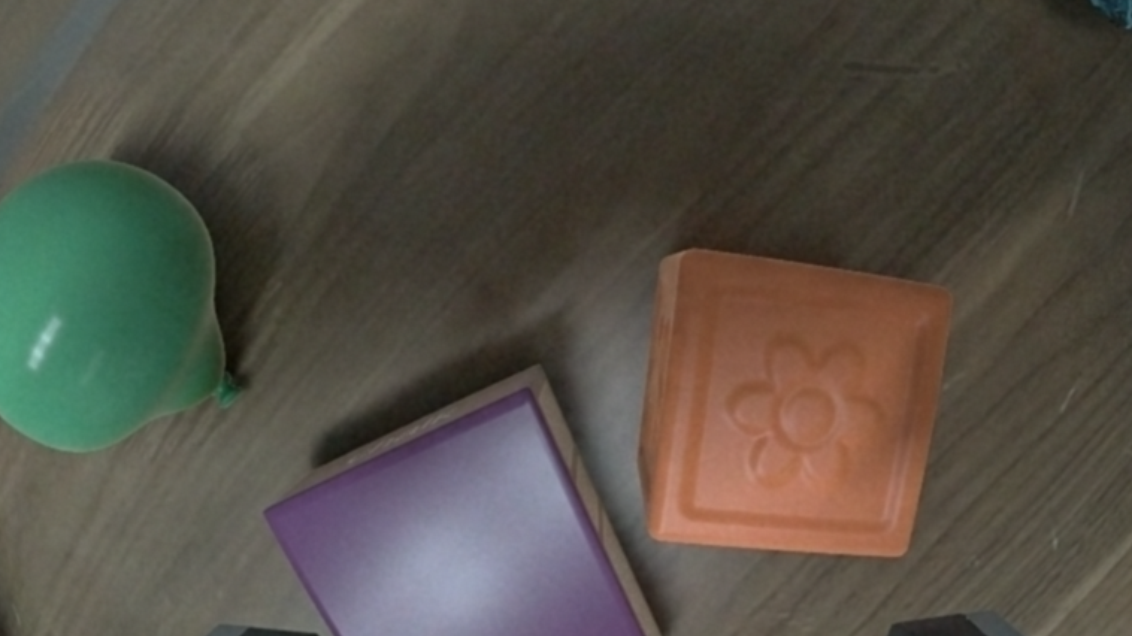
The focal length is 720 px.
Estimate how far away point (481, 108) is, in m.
0.170
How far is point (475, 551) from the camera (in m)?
0.156
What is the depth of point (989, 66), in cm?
17.0
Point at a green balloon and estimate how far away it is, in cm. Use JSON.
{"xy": [91, 324], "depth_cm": 11.7}
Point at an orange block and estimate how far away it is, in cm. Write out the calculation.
Location: (813, 450)
Edges: (772, 549), (808, 264)
Size in the image = √((808 − 772)² + (549 − 264)²) = 287 px
True size ≈ 5.4 cm
Distance from the camera = focal length × true size / size in the image = 720 × 5.4 / 287 = 13.5 cm
